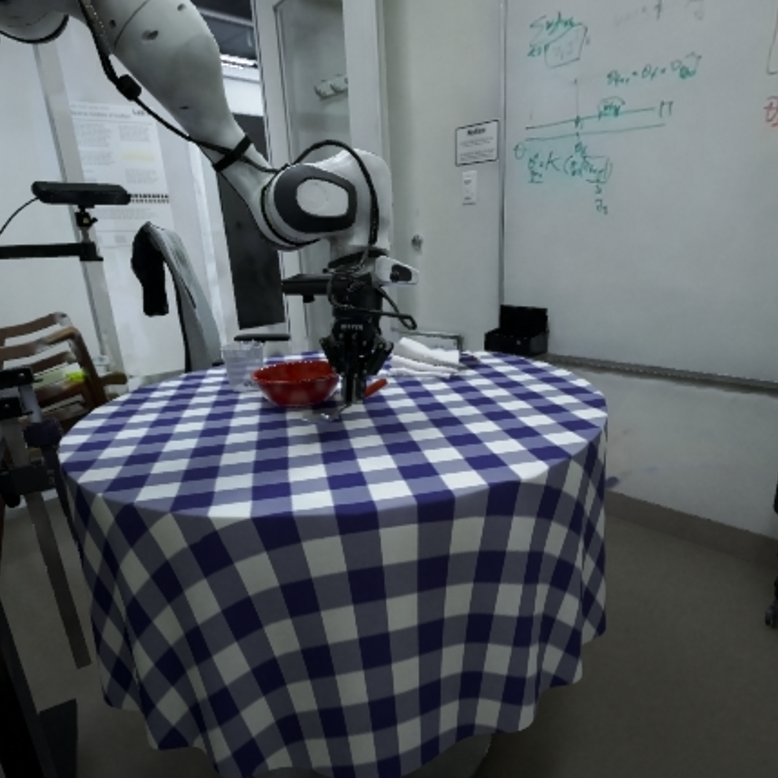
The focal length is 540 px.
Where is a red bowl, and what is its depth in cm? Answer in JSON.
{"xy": [274, 378], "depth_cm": 100.3}
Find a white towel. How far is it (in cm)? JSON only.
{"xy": [423, 365], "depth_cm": 109.1}
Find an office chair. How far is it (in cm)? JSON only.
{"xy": [147, 252], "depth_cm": 176.6}
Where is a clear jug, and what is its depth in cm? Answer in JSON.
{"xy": [249, 354], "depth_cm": 102.5}
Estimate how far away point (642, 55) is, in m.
1.53
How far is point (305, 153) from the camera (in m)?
0.71
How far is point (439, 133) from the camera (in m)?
2.12
